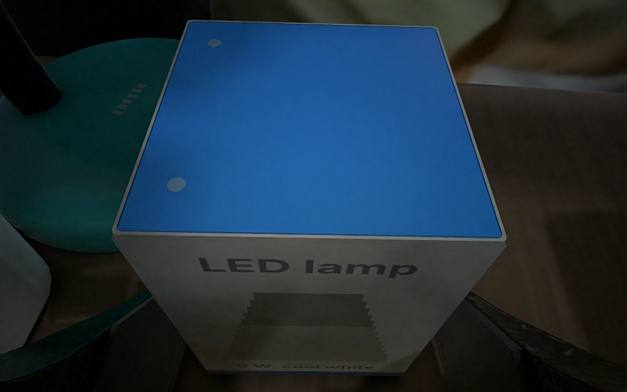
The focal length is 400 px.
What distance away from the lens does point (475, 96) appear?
239mm

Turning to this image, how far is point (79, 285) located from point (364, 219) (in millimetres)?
142

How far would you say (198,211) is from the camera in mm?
71

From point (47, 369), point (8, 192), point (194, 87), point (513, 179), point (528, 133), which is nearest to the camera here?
point (47, 369)

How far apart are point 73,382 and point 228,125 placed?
0.059m

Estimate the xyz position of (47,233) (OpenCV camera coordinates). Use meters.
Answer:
(-0.105, 0.015, 0.159)

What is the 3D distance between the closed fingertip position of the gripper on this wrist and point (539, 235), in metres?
0.111

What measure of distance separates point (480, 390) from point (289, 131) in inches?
3.20

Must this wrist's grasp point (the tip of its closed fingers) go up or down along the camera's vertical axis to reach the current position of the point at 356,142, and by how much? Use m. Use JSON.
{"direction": "up", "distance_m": 0.037}

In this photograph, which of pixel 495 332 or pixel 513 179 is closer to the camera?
pixel 495 332

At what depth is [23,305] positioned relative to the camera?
13.9 cm

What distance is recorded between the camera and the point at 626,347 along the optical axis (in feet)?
0.499

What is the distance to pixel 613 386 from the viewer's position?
65 mm

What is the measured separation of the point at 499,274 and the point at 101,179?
16.8cm

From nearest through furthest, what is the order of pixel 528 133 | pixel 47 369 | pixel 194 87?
pixel 47 369, pixel 194 87, pixel 528 133

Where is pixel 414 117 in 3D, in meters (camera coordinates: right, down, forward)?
(0.022, -0.017, 0.088)

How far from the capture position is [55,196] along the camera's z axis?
158mm

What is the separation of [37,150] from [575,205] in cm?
24.3

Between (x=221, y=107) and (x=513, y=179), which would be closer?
(x=221, y=107)

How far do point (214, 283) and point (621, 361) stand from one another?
0.511 ft

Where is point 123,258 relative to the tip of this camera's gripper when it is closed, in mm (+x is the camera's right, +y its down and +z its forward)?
(-80, 0, 29)

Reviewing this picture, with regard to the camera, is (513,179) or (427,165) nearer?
(427,165)

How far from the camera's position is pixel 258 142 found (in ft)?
0.269

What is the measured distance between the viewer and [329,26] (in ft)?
0.357

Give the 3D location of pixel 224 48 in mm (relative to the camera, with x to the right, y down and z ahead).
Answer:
(-22, -37, 101)

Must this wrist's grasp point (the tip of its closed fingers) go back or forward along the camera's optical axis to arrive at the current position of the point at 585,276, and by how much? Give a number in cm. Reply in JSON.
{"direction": "forward", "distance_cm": 2.8}

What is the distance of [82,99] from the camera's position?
0.187 metres
